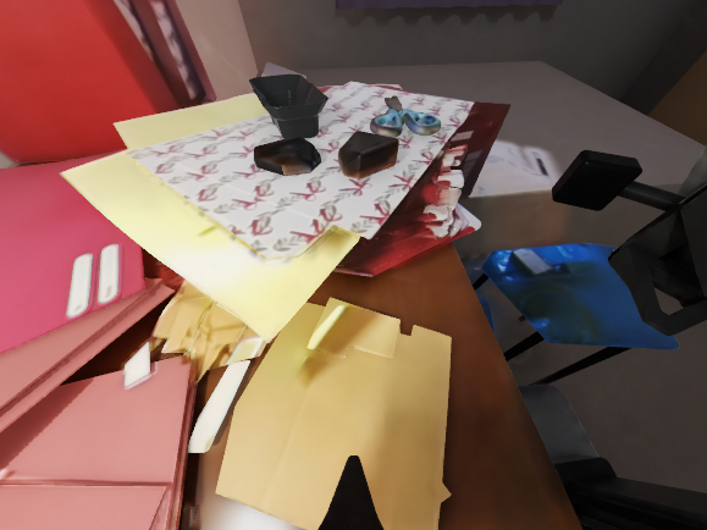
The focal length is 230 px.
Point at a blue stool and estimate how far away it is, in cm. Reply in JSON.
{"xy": [581, 293], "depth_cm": 49.3}
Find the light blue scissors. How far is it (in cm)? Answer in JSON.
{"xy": [410, 120], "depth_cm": 21.5}
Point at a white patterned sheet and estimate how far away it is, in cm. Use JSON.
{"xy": [326, 200], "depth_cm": 14.5}
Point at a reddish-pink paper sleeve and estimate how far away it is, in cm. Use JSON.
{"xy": [143, 434], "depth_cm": 13.1}
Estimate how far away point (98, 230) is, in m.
0.215
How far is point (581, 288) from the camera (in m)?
0.501
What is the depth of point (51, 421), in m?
0.134
